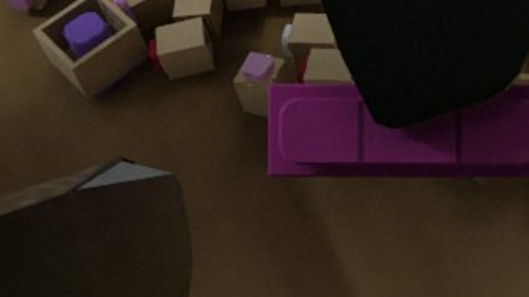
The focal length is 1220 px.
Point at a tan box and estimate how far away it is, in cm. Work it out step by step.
Pixel: (101, 40)
Edge pixels: (68, 6), (119, 81)
Span in the image = √((119 − 68)² + (81 − 6)²) = 91 px
Physical span ≈ 1.9 cm
Depth = focal length × physical span ÷ span in the image = 1220 × 1.9 ÷ 91 = 25.5 cm
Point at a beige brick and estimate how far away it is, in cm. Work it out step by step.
Pixel: (209, 3)
Edge pixels: (175, 4), (222, 11)
Span in the image = √((222 − 175)² + (11 − 4)²) = 48 px
Physical span ≈ 1.0 cm
Depth = focal length × physical span ÷ span in the image = 1220 × 1.0 ÷ 48 = 25.4 cm
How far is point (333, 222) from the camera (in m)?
0.224
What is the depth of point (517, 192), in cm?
22.2
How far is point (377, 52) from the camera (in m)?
0.095
